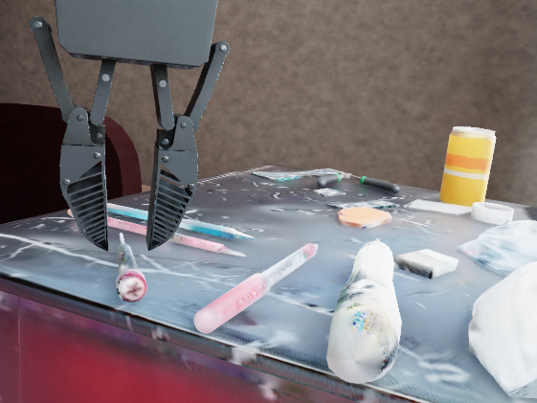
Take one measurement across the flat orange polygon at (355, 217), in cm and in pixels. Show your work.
Physical size ≈ 5.6 cm
Edge pixels: (337, 217), (391, 217)
Size in the image = 391 - 337 = 54 px
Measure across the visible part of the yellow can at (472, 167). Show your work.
Physical size ≈ 5.3 cm
Edge pixels: (445, 162), (489, 170)
Size in the image = sqrt((489 - 445)^2 + (170 - 162)^2) = 45 px
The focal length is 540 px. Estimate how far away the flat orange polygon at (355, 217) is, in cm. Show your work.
Distance = focal length * physical size / size in the image = 540 * 5.6 / 54 = 56.0 cm
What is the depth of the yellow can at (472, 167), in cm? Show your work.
Distance = focal length * physical size / size in the image = 540 * 5.3 / 45 = 63.6 cm
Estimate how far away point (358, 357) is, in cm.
21.9
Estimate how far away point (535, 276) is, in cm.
24.9
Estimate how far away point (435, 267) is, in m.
0.38
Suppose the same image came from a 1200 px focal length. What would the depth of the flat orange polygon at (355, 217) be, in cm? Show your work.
Distance = focal length * physical size / size in the image = 1200 * 5.6 / 54 = 124.4 cm
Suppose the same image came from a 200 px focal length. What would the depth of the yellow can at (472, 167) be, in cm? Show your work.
Distance = focal length * physical size / size in the image = 200 * 5.3 / 45 = 23.6 cm
